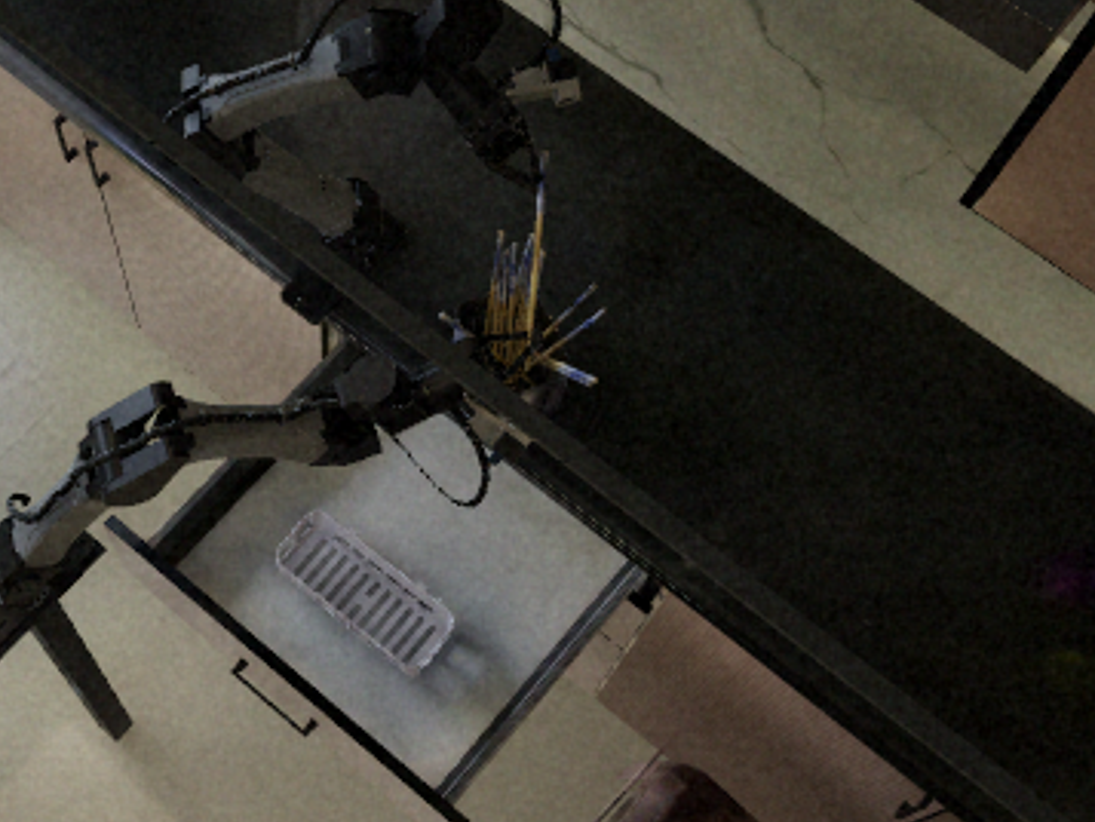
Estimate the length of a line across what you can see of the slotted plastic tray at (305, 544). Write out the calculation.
True size ≈ 11.2 cm
Edge pixels: (340, 621), (387, 561)
Size in the image = sqrt((387 - 340)^2 + (621 - 561)^2) = 76 px
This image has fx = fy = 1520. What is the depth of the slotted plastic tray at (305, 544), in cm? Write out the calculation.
Distance = focal length * true size / size in the image = 1520 * 11.2 / 76 = 224.0 cm
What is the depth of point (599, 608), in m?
2.076
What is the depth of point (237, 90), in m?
1.712
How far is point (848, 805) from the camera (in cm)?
221.7
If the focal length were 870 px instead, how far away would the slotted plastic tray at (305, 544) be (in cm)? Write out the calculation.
Distance = focal length * true size / size in the image = 870 * 11.2 / 76 = 128.2 cm
